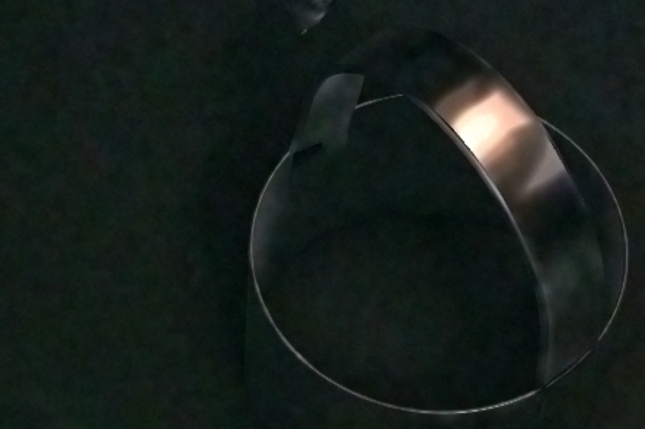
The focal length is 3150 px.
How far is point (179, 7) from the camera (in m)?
0.523
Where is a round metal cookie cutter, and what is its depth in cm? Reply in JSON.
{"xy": [473, 146], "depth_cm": 42.6}
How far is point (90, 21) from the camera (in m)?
0.520
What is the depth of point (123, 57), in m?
0.516
